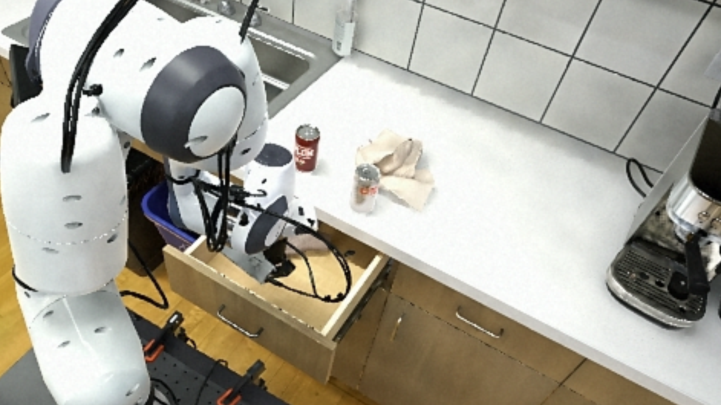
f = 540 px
**Question:** What distance separates the surface at 450,187 from the surface at 308,86?
**Answer:** About 1.7 ft.

**Question:** What distance separates the surface at 456,395 from the surface at 504,38?
**Answer:** About 3.1 ft.

**Question:** What distance separates the surface at 484,346 from the surface at 472,303?
**Answer:** About 0.5 ft.

**Question:** Tell me the distance from the camera to the surface at 484,346.
**Answer:** About 4.2 ft.

